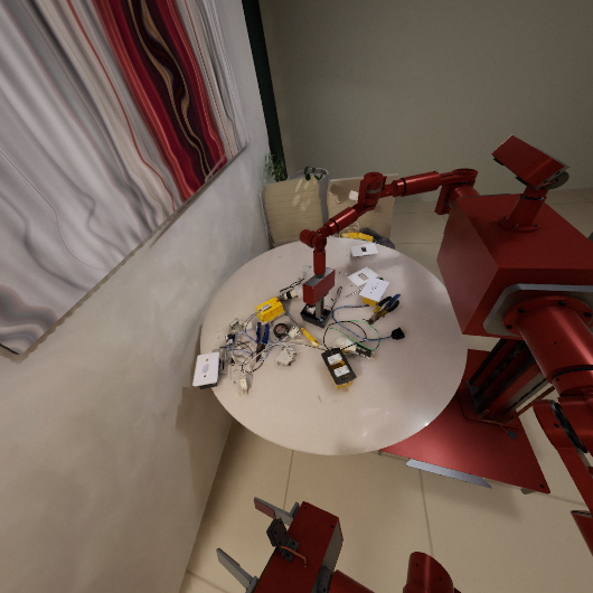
- Estimate the distance between the camera and point (111, 536). [millimetres]
- 739 mm from the camera.
- camera to point (515, 476) distance pls
[millimetres]
- The camera is 1054 mm from point (515, 476).
- Now find how far the white wall socket seen at (374, 291) is from point (251, 198). [millimetres]
- Just about 1196 mm.
- Distance of the double socket seen at (340, 369) from the lens, in millimetres?
- About 785 mm from the camera.
- Are the camera and point (526, 235) more than 300 mm apart?
- yes
- I'd like the distance from the camera to the white wall socket seen at (374, 291). [millimetres]
- It's 982 mm away.
- How far into the scene is point (564, 453), counting from the camera, in millimetres?
- Somewhere near 401 mm.
